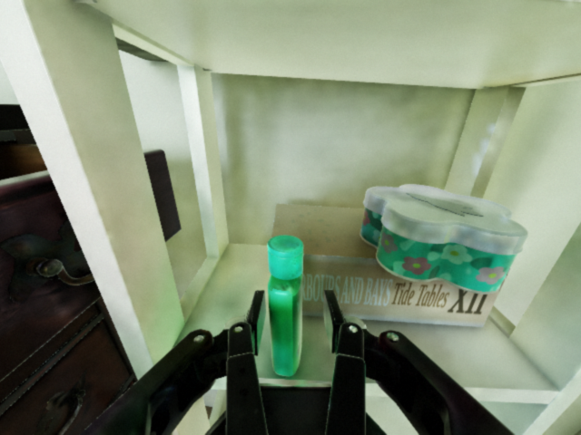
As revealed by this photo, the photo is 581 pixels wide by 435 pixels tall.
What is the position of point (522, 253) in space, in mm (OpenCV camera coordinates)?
(350, 53, 325)

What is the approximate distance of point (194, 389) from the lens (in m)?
0.11

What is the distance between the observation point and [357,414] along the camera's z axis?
0.07 m

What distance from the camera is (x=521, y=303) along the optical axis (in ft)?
1.19

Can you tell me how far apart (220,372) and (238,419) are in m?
0.05

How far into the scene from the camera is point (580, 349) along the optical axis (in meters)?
0.15

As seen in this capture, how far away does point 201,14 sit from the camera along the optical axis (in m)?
0.10

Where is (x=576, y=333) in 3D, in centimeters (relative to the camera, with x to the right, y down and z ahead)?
(20.0, 8.1, 15.0)

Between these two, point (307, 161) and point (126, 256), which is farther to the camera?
point (307, 161)

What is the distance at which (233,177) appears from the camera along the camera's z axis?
0.34m

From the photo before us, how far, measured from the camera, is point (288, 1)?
82mm

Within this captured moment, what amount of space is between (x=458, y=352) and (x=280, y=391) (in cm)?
18.2

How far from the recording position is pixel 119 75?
11.6cm

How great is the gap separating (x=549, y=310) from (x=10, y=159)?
531mm

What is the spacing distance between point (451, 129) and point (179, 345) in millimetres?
347

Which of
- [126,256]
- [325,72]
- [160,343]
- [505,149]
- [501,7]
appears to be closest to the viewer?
[501,7]

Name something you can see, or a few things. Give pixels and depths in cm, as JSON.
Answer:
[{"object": "flower shaped trinket box", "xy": [402, 258], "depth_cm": 15.5}, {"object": "green bottle", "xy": [290, 263], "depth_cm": 12.9}, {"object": "flower-shaped box lid", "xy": [452, 223], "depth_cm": 14.1}]
